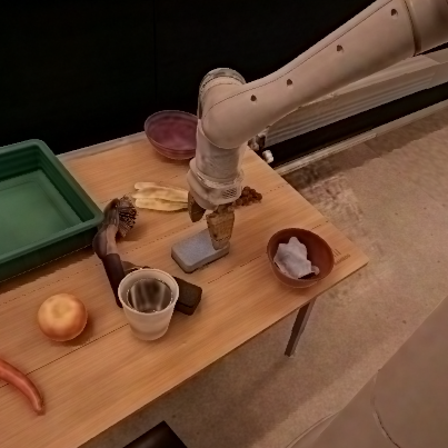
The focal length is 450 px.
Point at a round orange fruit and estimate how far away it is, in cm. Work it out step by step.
Position in the image: (72, 314)
Edges: (61, 293), (61, 341)
Span in the image = 341 − 293 = 48 px
Actual span ≈ 7.8 cm
Distance = focal length × actual span ÷ span in the image = 450 × 7.8 ÷ 48 = 73.1 cm
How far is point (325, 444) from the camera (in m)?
0.747
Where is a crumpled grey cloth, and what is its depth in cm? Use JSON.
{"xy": [299, 266], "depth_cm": 89.9}
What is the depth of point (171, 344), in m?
0.805
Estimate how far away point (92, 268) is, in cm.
86.4
